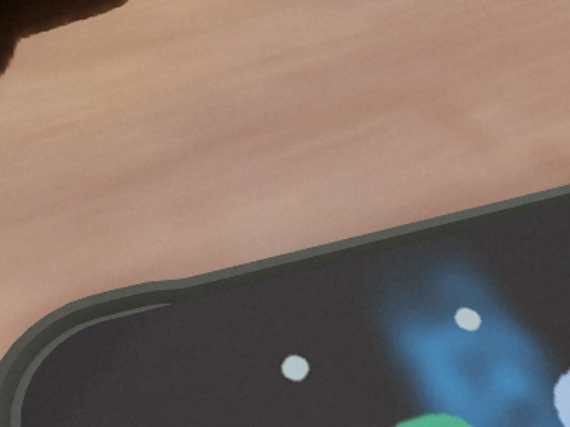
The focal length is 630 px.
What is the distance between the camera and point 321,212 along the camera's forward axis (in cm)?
8.1

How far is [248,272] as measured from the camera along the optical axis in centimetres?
6.2

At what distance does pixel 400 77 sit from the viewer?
9.9cm

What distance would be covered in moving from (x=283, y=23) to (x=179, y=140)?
0.032m

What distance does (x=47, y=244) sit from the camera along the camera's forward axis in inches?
3.01

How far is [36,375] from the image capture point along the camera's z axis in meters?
0.055

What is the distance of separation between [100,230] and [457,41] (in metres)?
0.066

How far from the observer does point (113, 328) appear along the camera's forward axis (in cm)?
5.8

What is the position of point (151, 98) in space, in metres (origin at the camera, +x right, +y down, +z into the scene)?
(-0.020, -0.017, 0.094)

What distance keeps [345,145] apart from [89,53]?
4.5cm

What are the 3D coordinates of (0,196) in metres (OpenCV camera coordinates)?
(-0.037, -0.002, 0.081)

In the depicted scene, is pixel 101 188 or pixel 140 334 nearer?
pixel 140 334

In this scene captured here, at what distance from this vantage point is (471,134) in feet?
0.299

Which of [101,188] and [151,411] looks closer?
[151,411]

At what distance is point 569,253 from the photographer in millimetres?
65

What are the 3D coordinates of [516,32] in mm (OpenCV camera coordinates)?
(39, -31, 107)

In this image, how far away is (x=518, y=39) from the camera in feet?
0.348

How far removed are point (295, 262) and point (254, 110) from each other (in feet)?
0.120

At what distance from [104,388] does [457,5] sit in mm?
91

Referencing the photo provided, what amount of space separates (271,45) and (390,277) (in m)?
0.054
